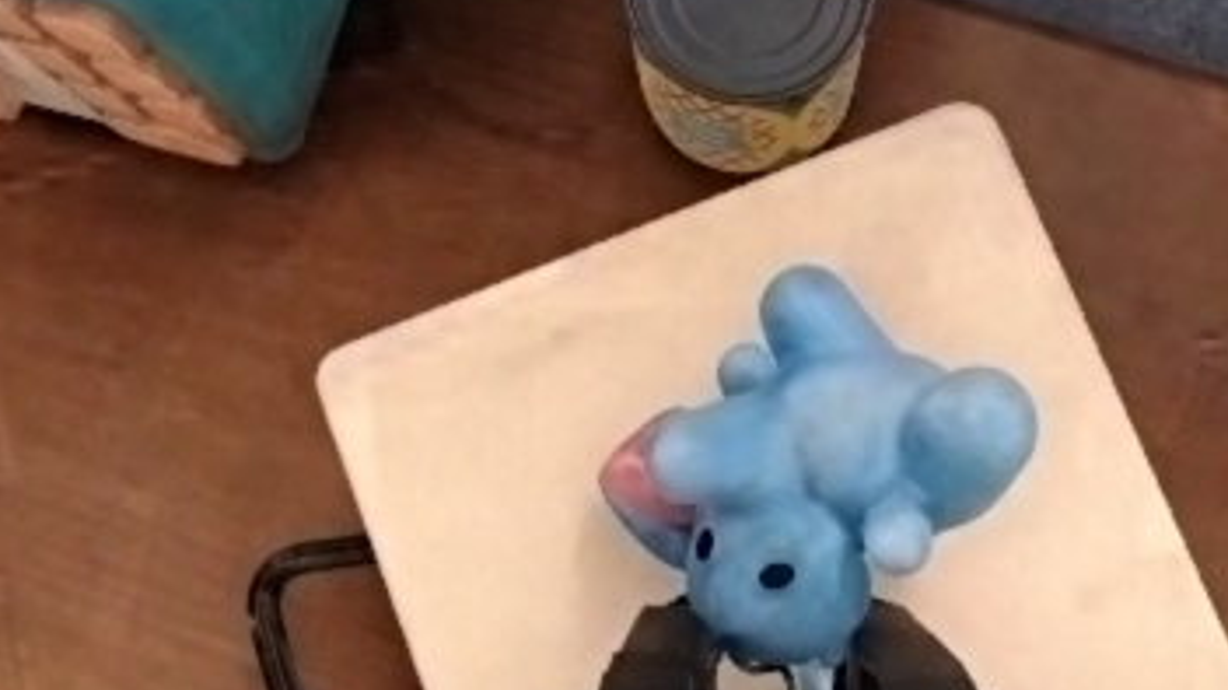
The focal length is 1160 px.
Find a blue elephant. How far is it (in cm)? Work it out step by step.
Position in the image: (778, 509)
Endpoints: (691, 410), (902, 576)
Size in the image = sqrt((902 - 691)**2 + (576 - 410)**2) = 268 px
Physical size ~ 4.1 cm
Distance from the camera = focal length * physical size / size in the image = 1160 * 4.1 / 268 = 17.7 cm
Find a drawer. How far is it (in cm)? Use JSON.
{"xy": [264, 621], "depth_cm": 28.5}
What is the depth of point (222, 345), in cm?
33.5
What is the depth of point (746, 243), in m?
0.236
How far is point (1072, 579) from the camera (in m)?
0.227
